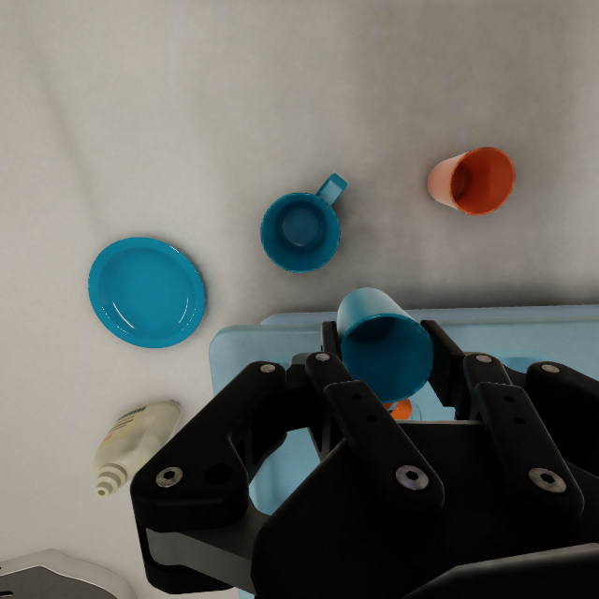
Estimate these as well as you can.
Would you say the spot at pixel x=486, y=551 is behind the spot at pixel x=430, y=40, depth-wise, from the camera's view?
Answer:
no
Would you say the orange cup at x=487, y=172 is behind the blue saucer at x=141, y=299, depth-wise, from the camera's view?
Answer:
no
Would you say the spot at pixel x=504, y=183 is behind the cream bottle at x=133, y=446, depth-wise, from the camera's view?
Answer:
no
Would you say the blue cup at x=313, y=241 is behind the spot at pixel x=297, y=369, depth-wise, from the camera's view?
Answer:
yes
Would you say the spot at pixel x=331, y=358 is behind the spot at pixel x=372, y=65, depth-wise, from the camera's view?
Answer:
no
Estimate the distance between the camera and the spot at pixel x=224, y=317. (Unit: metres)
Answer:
0.318 metres
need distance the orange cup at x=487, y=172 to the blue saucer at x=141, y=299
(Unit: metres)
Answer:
0.286 metres
